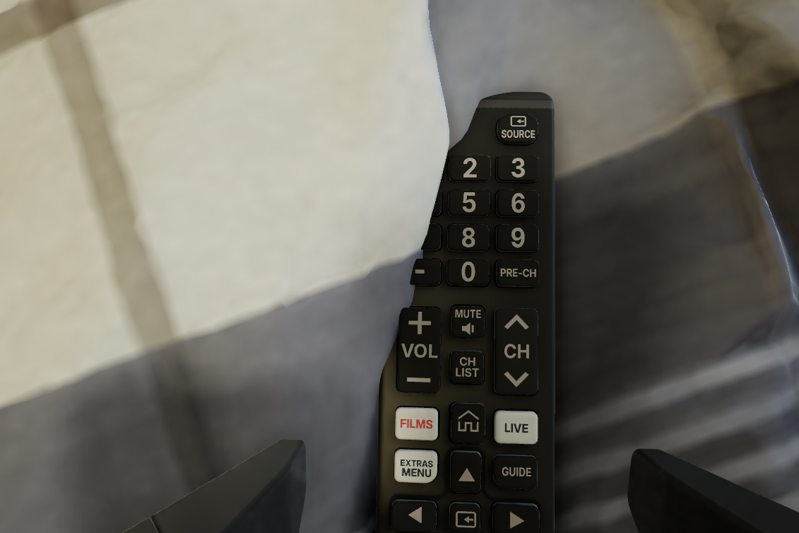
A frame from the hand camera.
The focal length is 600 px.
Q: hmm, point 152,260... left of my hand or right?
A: Left.
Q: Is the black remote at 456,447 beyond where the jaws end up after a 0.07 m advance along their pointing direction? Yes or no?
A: No.
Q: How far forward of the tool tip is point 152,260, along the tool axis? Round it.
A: 0.03 m.
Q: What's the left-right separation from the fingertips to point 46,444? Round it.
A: 0.09 m left.
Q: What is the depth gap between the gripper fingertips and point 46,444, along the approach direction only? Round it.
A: 0.02 m.
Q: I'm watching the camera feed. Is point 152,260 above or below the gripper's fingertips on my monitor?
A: Above.
